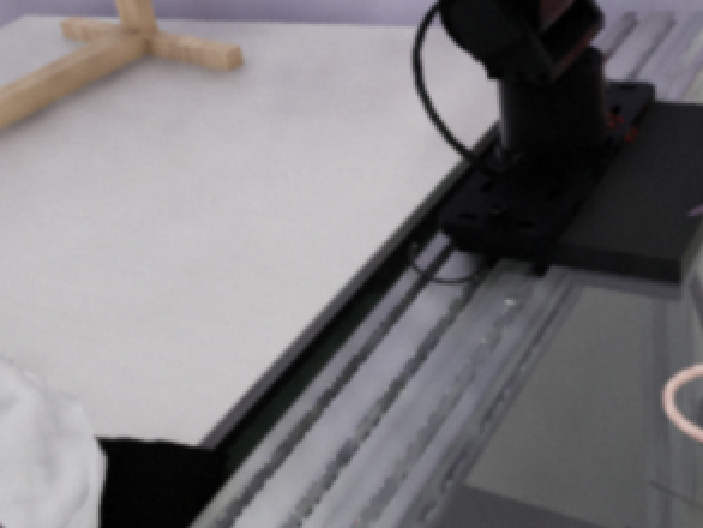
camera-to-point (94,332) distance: 0.620 meters
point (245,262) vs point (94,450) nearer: Point (94,450)
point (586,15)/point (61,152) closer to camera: Point (586,15)
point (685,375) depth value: 0.484 meters
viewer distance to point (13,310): 0.655 meters
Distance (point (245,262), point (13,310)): 0.160 meters
